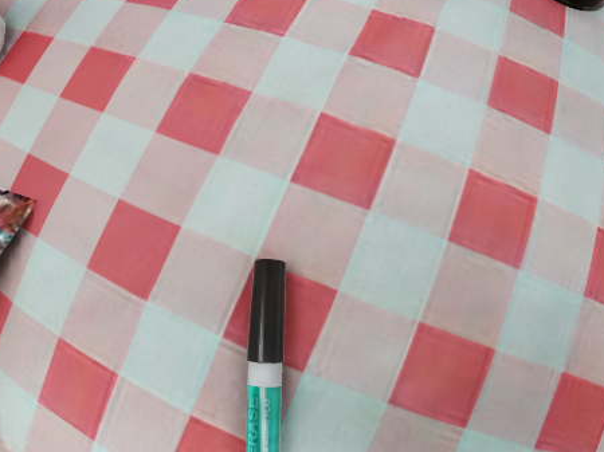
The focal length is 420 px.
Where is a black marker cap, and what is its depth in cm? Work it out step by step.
Position in the image: (262, 290)
Edges: (265, 363), (268, 259)
Size in the image = sqrt((268 - 265)^2 + (363 - 259)^2) = 104 px
Actual size: about 4.4 cm
Depth = focal length * actual size / size in the image = 420 * 4.4 / 104 = 17.8 cm
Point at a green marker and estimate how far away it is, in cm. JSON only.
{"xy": [267, 444], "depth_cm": 15.9}
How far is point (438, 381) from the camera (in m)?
0.179
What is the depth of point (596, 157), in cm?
20.4
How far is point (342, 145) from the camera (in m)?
0.207
